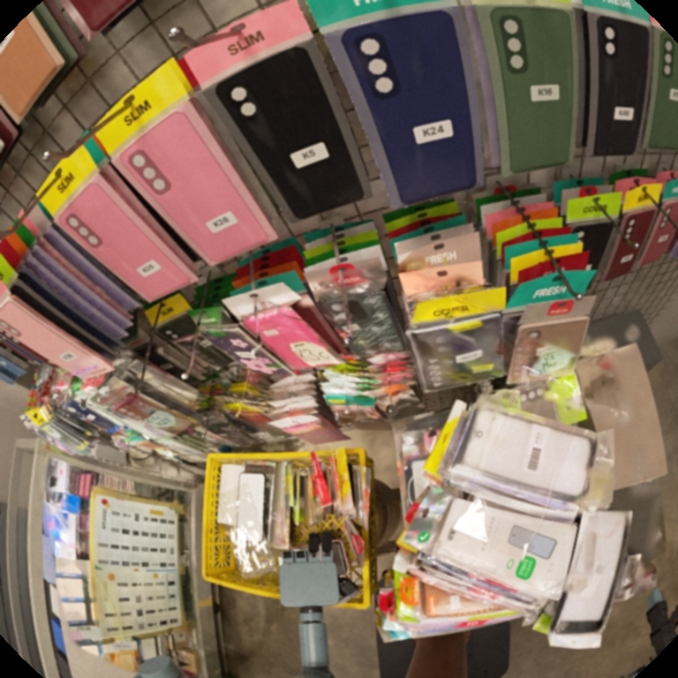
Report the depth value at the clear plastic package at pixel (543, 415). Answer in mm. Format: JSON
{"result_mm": 318}
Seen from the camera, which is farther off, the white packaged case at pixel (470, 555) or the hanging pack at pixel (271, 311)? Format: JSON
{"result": "hanging pack"}
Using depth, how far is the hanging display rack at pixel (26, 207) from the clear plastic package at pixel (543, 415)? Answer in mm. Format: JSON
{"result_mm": 812}
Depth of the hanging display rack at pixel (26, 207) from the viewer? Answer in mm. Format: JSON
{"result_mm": 279}
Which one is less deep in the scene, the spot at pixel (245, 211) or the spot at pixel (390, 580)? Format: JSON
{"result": "spot at pixel (245, 211)"}
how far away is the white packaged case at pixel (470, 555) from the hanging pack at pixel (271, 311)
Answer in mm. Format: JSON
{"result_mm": 399}
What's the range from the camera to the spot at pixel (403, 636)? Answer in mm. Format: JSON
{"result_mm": 326}
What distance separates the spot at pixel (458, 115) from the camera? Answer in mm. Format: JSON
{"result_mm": 191}
